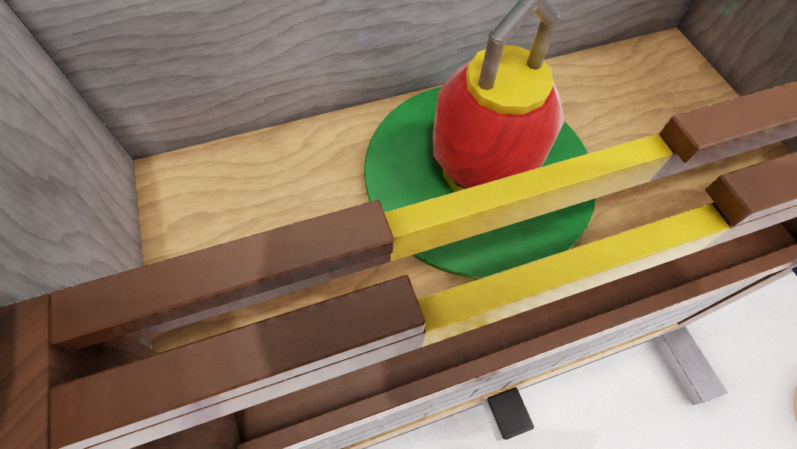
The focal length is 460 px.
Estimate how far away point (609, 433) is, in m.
0.216
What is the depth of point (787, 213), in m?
0.070
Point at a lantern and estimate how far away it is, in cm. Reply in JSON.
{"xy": [519, 107], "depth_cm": 10.6}
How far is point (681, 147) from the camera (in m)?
0.070
